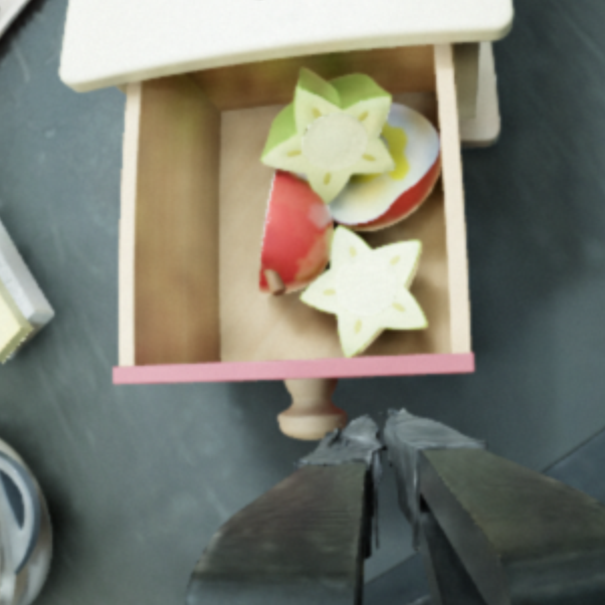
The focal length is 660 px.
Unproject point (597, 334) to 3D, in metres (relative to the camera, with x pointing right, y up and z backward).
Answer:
(0.127, -0.013, -0.265)

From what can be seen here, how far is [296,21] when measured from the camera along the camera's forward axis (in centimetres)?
19.1

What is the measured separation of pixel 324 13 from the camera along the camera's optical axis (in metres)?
0.19

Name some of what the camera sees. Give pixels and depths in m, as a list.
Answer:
- green toy vegetable (338,117): 0.223 m

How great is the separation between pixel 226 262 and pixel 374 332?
0.08 metres

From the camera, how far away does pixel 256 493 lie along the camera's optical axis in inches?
11.46

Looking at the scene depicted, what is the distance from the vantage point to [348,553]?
0.247 feet

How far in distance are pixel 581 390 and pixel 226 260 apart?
165 mm

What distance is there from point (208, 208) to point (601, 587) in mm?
238

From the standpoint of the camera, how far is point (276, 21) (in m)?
0.19

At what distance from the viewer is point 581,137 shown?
0.901 feet

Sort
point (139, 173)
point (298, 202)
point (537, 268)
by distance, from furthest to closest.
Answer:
point (537, 268) → point (298, 202) → point (139, 173)

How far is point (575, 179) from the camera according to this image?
0.897ft

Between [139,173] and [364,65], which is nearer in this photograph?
[139,173]

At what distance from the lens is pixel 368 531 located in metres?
0.12

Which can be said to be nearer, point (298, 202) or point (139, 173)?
point (139, 173)

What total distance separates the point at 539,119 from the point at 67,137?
24.0cm

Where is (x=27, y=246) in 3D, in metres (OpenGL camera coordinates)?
(-0.148, 0.032, -0.333)
